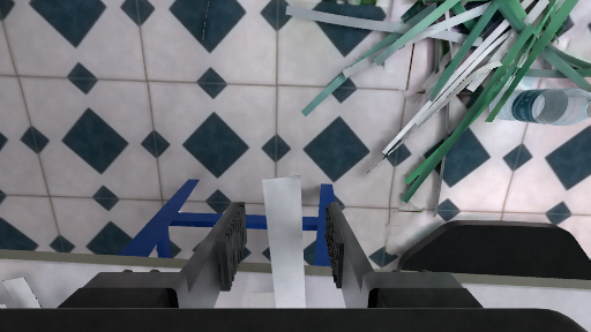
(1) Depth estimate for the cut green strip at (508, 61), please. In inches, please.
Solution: 20.9 inches
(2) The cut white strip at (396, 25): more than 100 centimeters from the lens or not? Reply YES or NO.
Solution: NO
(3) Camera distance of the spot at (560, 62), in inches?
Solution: 21.0 inches
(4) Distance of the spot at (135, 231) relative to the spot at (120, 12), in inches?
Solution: 21.4 inches
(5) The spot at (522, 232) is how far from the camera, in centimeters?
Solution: 61.8 centimeters
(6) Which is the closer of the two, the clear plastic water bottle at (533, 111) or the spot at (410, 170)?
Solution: The clear plastic water bottle at (533, 111)
